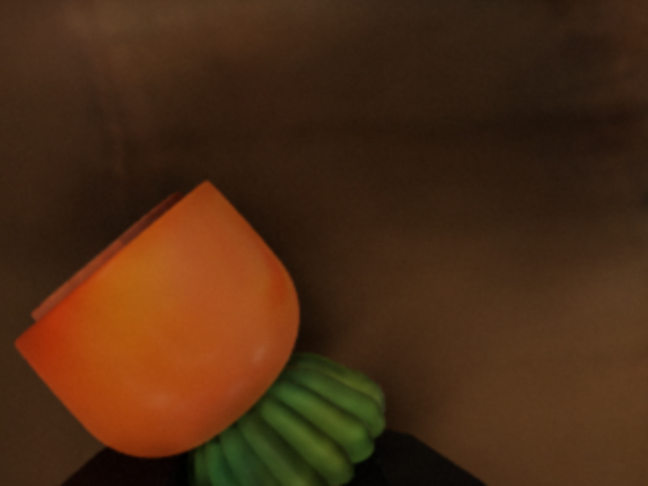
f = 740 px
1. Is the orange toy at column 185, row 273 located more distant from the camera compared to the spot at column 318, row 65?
no
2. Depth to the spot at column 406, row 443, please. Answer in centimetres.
11.1cm
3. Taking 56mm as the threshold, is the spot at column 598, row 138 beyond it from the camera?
yes
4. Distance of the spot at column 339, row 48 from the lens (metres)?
0.119m
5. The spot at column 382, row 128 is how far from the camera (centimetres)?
12.5cm
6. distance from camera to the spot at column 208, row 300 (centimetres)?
9.0cm
